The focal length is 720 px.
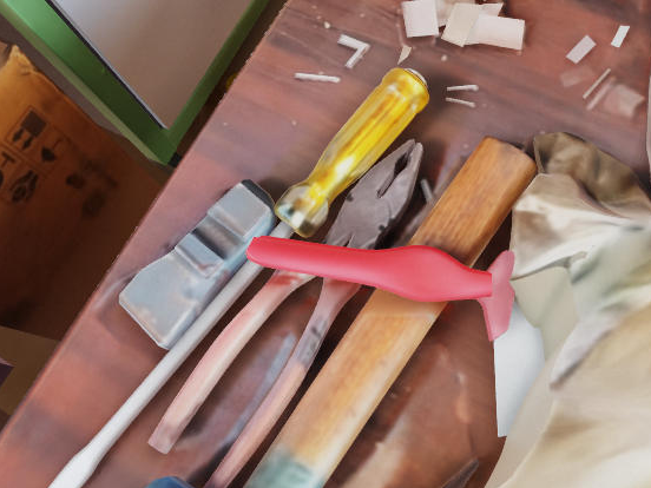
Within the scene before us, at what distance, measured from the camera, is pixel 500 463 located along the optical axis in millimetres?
326

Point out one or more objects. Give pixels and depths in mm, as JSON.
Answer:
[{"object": "pliers", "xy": [198, 377], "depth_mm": 376}, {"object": "sledge hammer", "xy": [341, 395], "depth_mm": 350}, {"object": "white paper scrap", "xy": [425, 19], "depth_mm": 427}, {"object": "yellow handled screwdriver", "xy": [382, 124], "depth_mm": 392}]

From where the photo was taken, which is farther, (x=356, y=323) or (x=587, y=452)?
(x=356, y=323)

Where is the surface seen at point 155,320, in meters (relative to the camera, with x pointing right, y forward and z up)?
(-0.090, 0.387, -0.040)

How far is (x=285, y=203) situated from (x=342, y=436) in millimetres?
125

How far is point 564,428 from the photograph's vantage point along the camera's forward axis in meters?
0.284

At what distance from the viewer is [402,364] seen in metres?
0.359

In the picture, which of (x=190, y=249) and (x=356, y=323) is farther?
(x=190, y=249)

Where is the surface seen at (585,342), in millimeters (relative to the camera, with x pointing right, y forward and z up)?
(111, 307, -42)

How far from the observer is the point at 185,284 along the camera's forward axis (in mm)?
391

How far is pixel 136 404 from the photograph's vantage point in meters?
0.383

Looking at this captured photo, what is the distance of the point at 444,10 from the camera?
432 millimetres

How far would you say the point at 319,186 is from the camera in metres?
0.392

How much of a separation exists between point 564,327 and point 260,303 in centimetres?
15.4

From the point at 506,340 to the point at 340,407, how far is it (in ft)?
0.283

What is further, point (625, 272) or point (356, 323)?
point (356, 323)

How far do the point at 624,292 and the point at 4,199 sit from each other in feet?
2.409

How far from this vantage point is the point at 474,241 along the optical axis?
367mm
